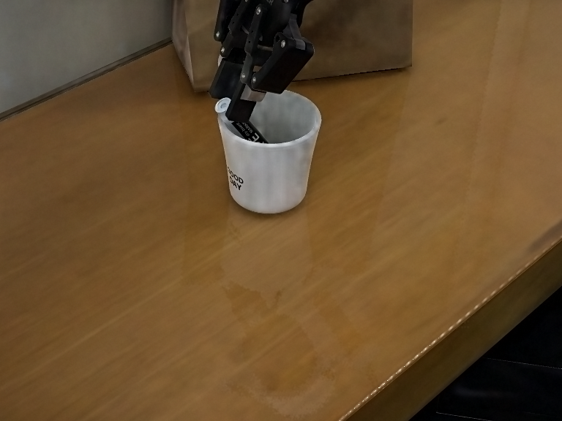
Is it the surface at (314, 324) or the surface at (23, 72) that's closer to the camera? Answer in JSON.
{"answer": "surface at (314, 324)"}
At what distance from the camera does the surface at (268, 117) appear (cm)? Answer in JSON.
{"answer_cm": 97.8}
Does the surface at (91, 401) fall at a range of less than 180 cm from the camera? Answer in JSON.
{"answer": true}
